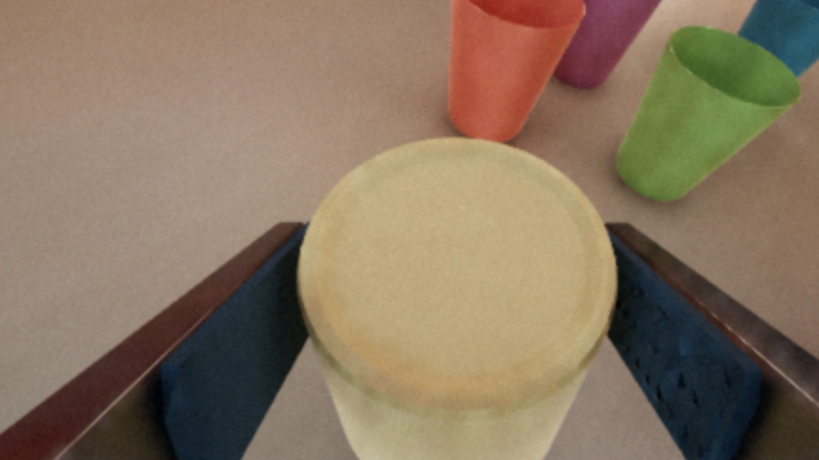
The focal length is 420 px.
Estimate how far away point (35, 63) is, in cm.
25.1
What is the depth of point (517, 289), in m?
0.07
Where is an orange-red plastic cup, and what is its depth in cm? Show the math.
Position in the image: (493, 52)
Edge pixels: (450, 48), (564, 52)
Size in the image = √((564 − 450)² + (52 − 48)²) = 114 px
True size ≈ 6.5 cm
Depth = focal length × true size ÷ size in the image = 420 × 6.5 ÷ 114 = 23.9 cm
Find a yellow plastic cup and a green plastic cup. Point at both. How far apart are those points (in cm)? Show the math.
Yellow plastic cup: at (489, 301), depth ≈ 6.6 cm
Green plastic cup: at (664, 162), depth ≈ 25.5 cm
Gap across the image ≈ 14.3 cm
Depth gap = 25.5 − 6.6 = 18.9 cm
Straight-line distance = √(gap across the image² + depth gap²) = √(14.3² + 18.9²) = 23.7 cm
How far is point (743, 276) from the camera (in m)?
0.26
